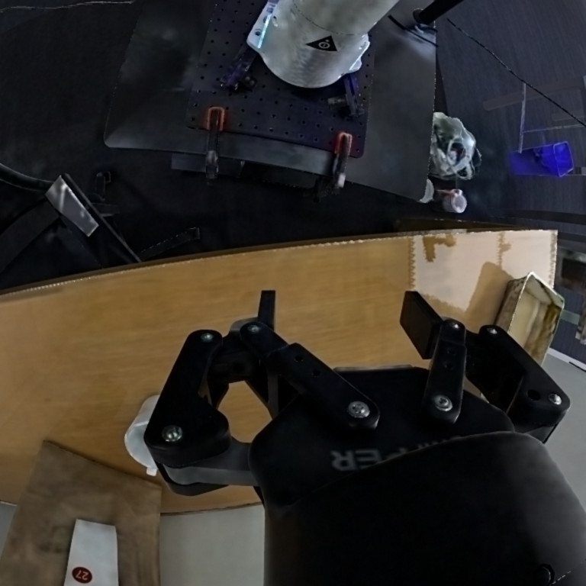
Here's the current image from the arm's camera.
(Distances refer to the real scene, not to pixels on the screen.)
1. Measure how far the point at x=132, y=566 and the point at x=37, y=468 are from each other.
23.7cm
2. How much farther from the viewer is the point at x=164, y=237 than the point at x=75, y=321?
74.1cm
3. Please report the distance between the lens and the point at x=52, y=400.
39.0cm
4. Depth reading at the point at x=37, y=468?
33.3cm
5. So how far away from us is the point at x=132, y=566 in this picture?
28.6cm
6. Are the camera and the point at x=178, y=571 separated by more than 70cm?
no
7. What's the distance from my viewpoint to the point at x=193, y=265?
40.6cm
